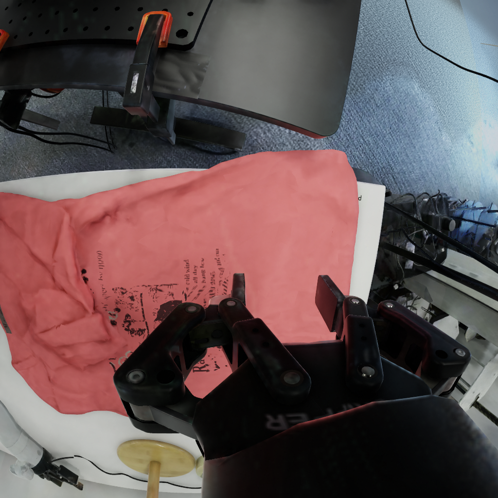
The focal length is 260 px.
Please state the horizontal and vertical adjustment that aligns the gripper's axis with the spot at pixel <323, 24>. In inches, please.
Right: 2.5 inches, up: 9.8 inches.

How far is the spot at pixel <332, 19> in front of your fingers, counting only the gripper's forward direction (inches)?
3.8 inches.

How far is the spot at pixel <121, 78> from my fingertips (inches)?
9.0 inches.

